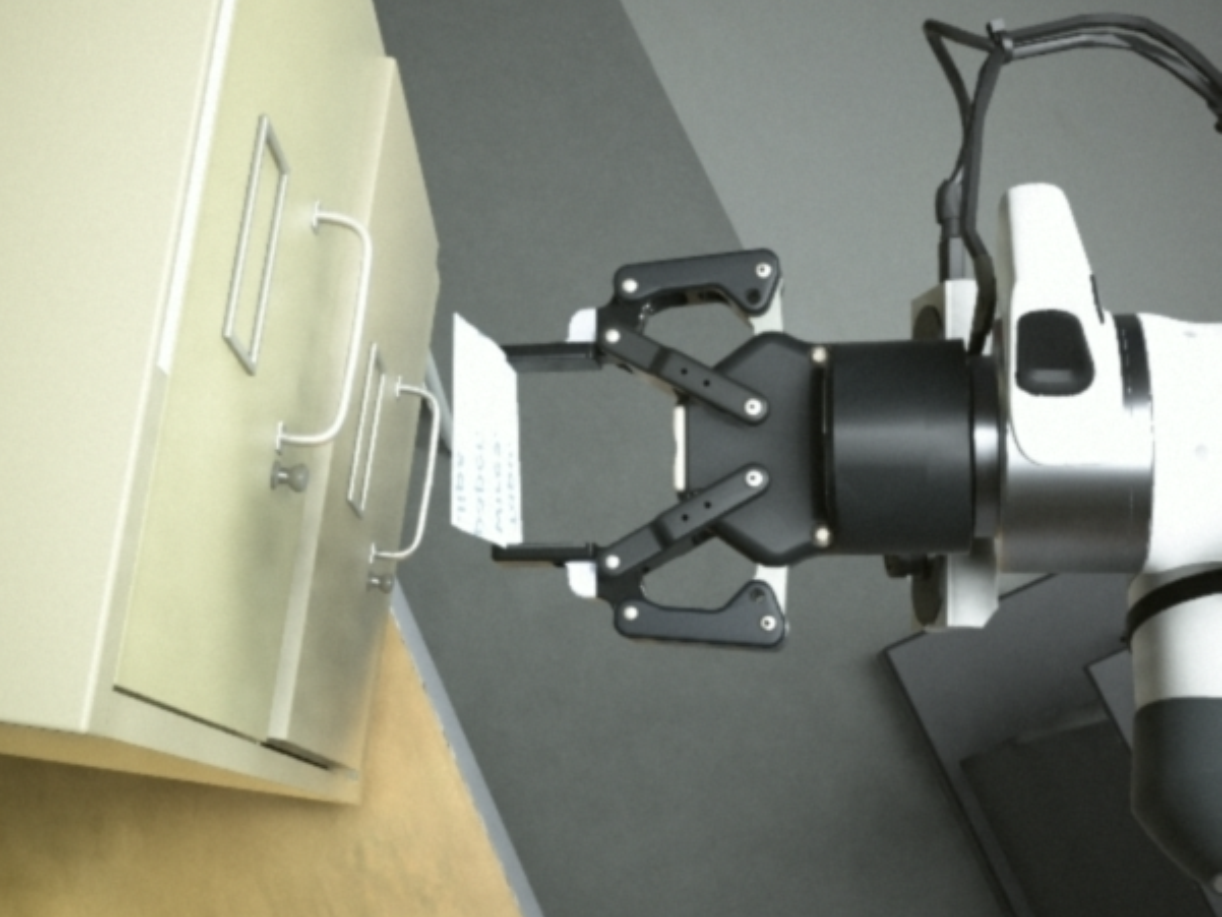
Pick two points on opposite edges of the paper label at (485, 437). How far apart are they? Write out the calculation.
Physical span: about 7.1 cm
Endpoints: (485, 337), (485, 538)
Span in pixels = 538 - 337 = 201 px
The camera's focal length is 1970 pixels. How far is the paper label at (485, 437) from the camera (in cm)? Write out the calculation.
Distance = focal length * physical span / span in pixels = 1970 * 7.1 / 201 = 69.6 cm
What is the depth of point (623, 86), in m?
2.395
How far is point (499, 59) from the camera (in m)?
2.414
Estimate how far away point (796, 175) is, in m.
2.356
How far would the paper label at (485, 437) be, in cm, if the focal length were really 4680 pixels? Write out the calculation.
Distance = focal length * physical span / span in pixels = 4680 * 7.1 / 201 = 165.3 cm
